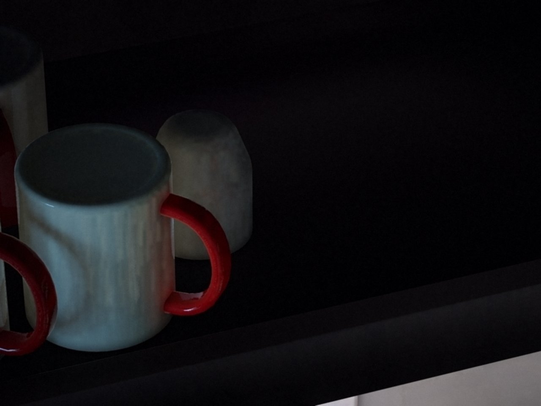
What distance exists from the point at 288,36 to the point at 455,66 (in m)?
0.114

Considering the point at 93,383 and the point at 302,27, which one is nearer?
the point at 93,383

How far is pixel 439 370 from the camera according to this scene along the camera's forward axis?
46.76 inches

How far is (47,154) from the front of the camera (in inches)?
44.06

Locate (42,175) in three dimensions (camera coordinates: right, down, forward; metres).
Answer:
(-0.118, -0.014, 1.104)

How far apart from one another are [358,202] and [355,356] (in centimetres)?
12.0

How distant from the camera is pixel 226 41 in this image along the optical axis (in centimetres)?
139.6

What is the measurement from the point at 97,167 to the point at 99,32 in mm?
281

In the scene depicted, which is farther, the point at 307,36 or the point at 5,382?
the point at 307,36

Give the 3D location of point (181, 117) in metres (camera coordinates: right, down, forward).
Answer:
(-0.049, -0.048, 1.186)

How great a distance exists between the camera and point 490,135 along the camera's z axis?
4.279 ft

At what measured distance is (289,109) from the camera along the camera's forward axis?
132.8 centimetres

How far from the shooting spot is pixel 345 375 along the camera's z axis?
3.819 ft

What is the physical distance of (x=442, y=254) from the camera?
1203mm

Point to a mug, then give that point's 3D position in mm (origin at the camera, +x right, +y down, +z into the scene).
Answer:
[111,251], at (-82, 25, 1095)

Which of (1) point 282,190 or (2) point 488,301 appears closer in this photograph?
(2) point 488,301

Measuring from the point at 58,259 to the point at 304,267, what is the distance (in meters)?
0.158

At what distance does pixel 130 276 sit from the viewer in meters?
1.108
